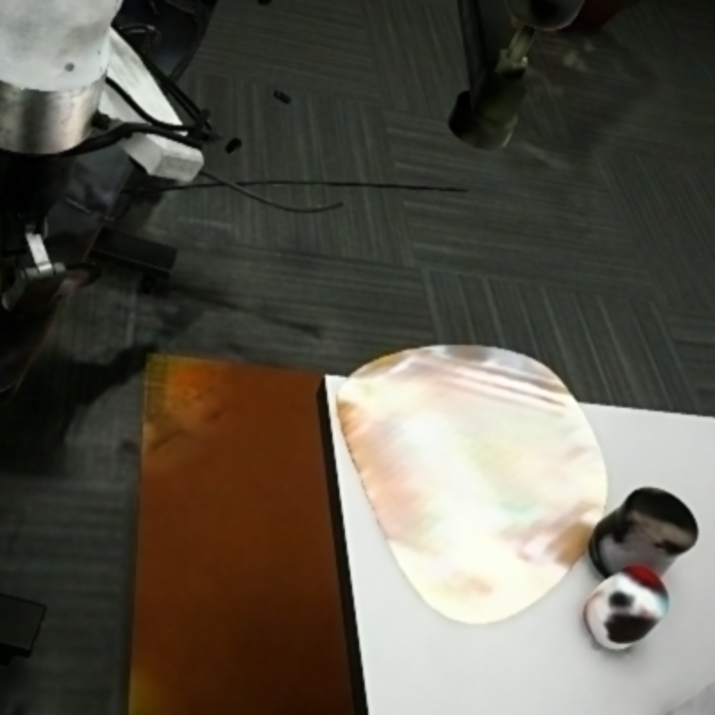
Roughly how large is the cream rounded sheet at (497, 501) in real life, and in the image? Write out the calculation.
Actual size ≈ 26.5 cm
Edges: (421, 348), (543, 593)
Size in pixels = √((543 - 421)² + (593 - 348)²) = 274 px
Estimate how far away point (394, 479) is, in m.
0.810
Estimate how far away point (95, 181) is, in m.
0.816
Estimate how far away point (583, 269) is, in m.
2.203
